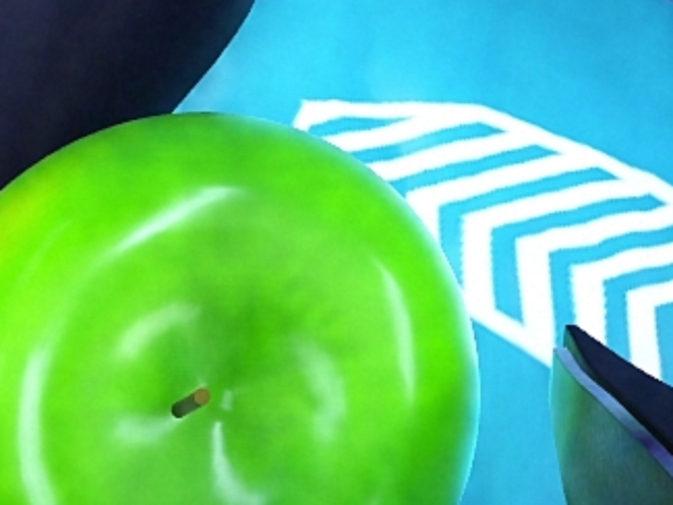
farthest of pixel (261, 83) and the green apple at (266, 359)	Pixel (261, 83)
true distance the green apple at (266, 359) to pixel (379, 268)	1.8 cm
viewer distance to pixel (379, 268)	12.7 cm
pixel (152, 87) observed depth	17.7 cm
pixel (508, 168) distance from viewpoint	19.9 cm
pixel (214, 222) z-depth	12.1 cm
